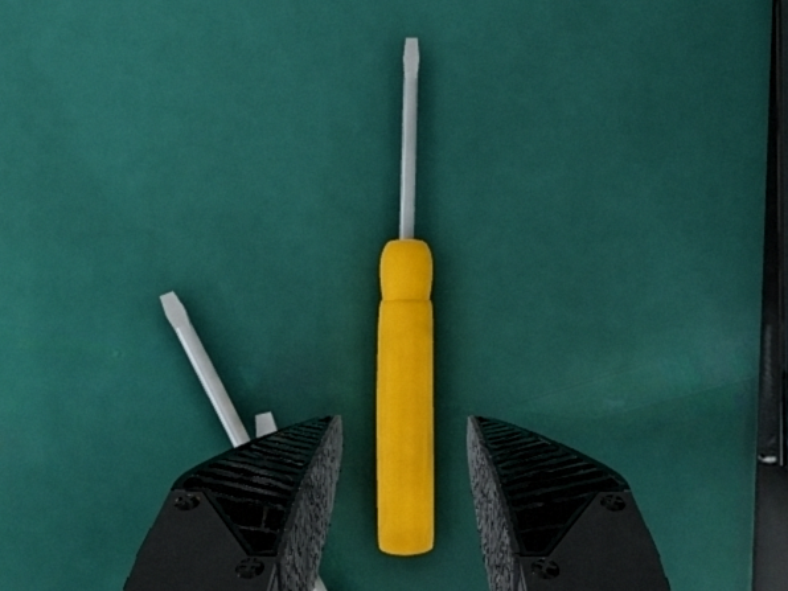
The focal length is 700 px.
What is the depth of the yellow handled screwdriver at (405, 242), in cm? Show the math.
True span ≈ 16.7 cm
Edge pixels: (405, 45), (405, 555)
Apparent span = 555 − 45 = 510 px
Distance from the camera = focal length × true span / apparent span = 700 × 16.7 / 510 = 22.9 cm
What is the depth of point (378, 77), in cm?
23.7
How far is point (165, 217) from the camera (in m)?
0.24
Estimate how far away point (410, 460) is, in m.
0.23
